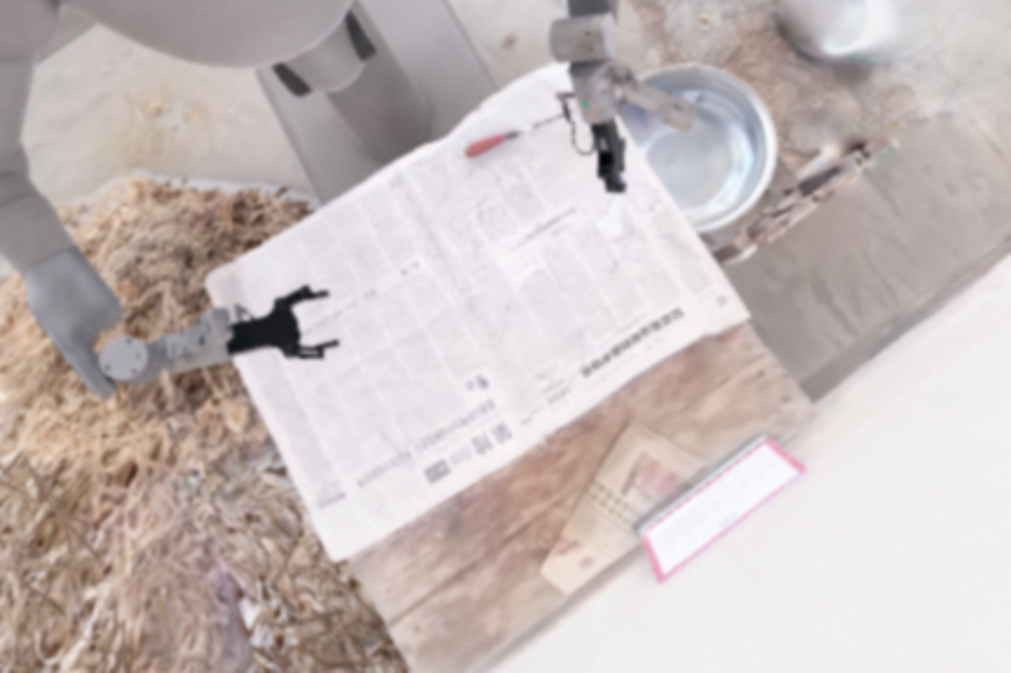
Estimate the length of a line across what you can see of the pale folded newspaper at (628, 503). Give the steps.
Physical span: about 27.9 cm
Edges: (572, 593), (668, 441)
Span in the image = sqrt((668 - 572)^2 + (593 - 441)^2) = 180 px
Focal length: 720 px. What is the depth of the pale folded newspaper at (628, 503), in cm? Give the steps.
Depth = focal length * physical span / span in the image = 720 * 27.9 / 180 = 111.6 cm
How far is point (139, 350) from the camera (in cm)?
96.0
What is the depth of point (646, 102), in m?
1.00
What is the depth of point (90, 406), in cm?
177.1
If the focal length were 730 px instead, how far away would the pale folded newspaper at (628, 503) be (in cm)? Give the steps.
Depth = focal length * physical span / span in the image = 730 * 27.9 / 180 = 113.2 cm
